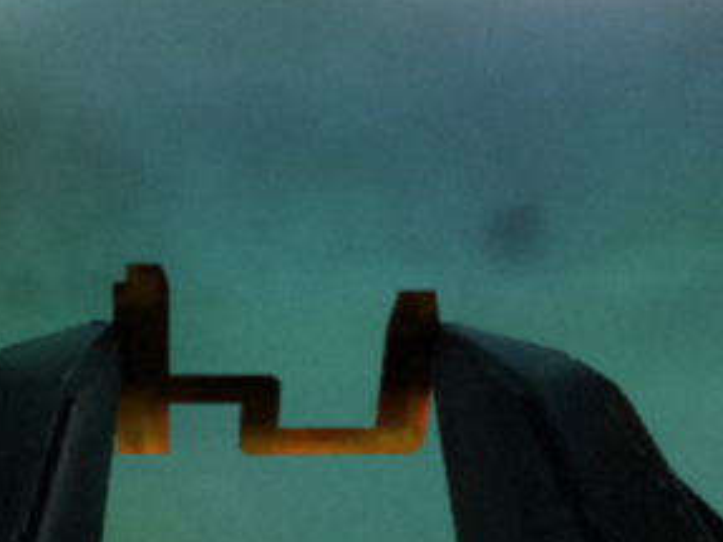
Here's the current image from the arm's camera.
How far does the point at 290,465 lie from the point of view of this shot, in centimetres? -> It's roughly 16.2 centimetres from the lens.
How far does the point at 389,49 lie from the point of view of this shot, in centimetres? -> It's roughly 12.9 centimetres from the lens.
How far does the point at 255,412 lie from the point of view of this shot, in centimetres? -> It's roughly 10.6 centimetres from the lens.
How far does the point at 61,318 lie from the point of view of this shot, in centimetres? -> It's roughly 14.3 centimetres from the lens.
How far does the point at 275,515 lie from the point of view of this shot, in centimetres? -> It's roughly 16.7 centimetres from the lens.
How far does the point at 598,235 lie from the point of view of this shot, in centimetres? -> It's roughly 14.7 centimetres from the lens.
